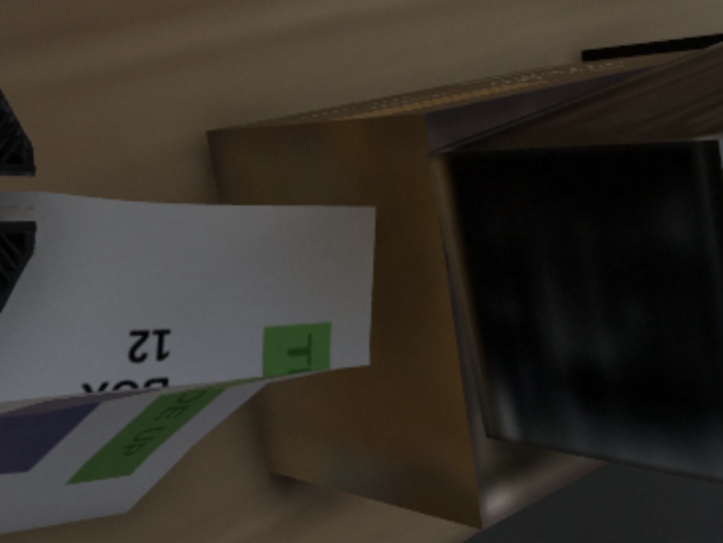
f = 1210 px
Prompt: Depth ordering question: the spot at pixel (429, 463) in front of the dark grey box at (619, 295) relative to the camera?
(A) No
(B) Yes
Response: A

Prompt: Relative to the camera, is the spot at pixel (516, 484) nearer than the spot at pixel (652, 257)?
(A) No
(B) Yes
Response: A

Prompt: Which one's nearer, the spot at pixel (22, 463) or the spot at pixel (210, 255)?
(A) the spot at pixel (22, 463)
(B) the spot at pixel (210, 255)
Response: B

Prompt: Estimate how far from the lens the spot at pixel (109, 204) is.
(A) 48 mm
(B) 103 mm
(C) 224 mm
(D) 22 mm
Response: C

Prompt: Estimate, in the real 3D scene, the distance from the spot at pixel (109, 204) to the dark grey box at (619, 295).
(A) 60 mm
(B) 19 mm
(C) 34 mm
(D) 106 mm
Response: D

